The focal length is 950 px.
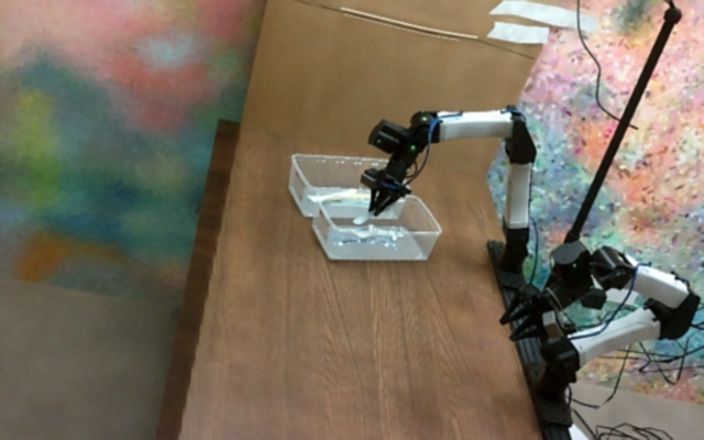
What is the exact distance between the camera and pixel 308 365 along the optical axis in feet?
6.778

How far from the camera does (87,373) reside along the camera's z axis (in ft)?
9.676

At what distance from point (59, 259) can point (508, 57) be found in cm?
161.7

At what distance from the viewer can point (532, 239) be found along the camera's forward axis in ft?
10.557

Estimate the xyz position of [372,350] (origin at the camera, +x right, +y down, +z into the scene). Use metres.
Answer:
(0.046, 0.297, 2.168)

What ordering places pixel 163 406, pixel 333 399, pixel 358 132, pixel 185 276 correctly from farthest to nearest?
1. pixel 185 276
2. pixel 358 132
3. pixel 333 399
4. pixel 163 406

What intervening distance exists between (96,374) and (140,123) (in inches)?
31.14

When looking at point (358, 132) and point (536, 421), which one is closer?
point (536, 421)

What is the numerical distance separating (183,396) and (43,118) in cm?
137.3

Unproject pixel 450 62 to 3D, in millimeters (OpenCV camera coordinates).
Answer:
(295, -473, 2847)

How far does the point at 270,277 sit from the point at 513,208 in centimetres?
65.3

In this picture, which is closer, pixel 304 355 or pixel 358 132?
pixel 304 355

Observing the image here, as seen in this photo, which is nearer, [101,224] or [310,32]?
[310,32]

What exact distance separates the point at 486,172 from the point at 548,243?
0.370 meters

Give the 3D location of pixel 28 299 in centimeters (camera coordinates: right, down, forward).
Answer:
(-107.9, 26.6, 316.5)

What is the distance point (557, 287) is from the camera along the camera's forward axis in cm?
195.4

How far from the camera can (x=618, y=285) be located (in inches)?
76.54

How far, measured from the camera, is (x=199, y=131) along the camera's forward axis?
116.69 inches

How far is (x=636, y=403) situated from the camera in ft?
11.637

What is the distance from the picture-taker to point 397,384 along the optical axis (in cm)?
209.0

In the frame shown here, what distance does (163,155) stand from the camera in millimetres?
3005

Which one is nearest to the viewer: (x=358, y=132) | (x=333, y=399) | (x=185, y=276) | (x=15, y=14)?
(x=333, y=399)

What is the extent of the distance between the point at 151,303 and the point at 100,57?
2.988 feet
